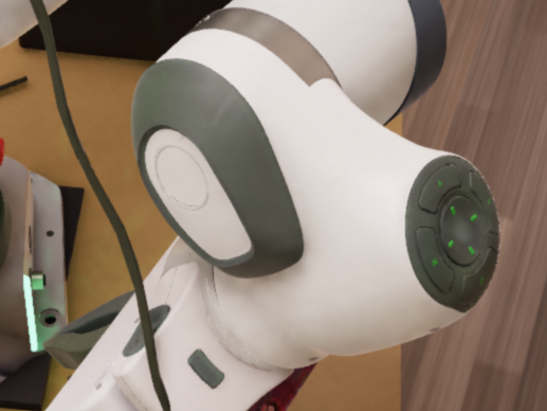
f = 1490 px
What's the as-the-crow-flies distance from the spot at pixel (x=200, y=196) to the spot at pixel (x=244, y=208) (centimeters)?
Around 2.5 centimeters, point to point.
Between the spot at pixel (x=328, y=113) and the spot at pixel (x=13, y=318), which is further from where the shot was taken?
The more distant is the spot at pixel (x=13, y=318).
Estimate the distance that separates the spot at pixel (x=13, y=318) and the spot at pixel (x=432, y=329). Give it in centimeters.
approx 43.5 centimeters
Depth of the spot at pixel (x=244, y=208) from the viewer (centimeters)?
66.4 centimeters.
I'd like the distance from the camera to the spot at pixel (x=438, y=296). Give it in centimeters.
66.1 centimeters from the camera.
